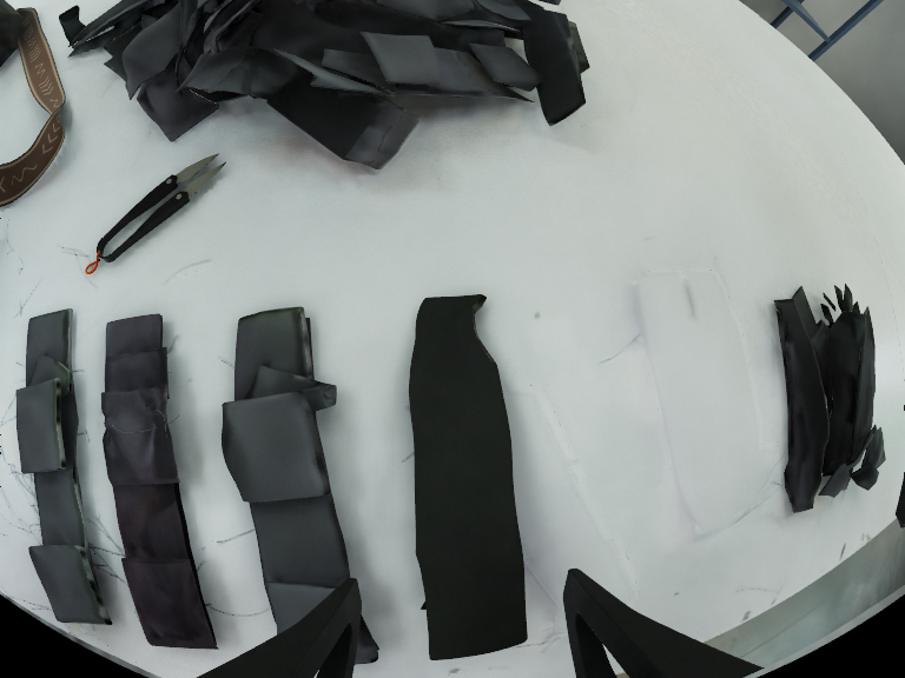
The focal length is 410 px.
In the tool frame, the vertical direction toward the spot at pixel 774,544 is down.
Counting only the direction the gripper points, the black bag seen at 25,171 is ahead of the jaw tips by 10.5 centimeters.
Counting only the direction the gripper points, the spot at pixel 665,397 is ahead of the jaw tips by 15.5 centimeters.
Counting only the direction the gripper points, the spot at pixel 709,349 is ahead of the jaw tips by 18.1 centimeters.
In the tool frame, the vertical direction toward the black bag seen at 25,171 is up.
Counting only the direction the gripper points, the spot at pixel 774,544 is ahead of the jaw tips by 12.1 centimeters.
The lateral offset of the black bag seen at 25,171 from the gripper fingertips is 34.1 centimeters to the left.
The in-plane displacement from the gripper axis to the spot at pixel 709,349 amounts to 20.3 centimeters to the right and 3.4 centimeters up.
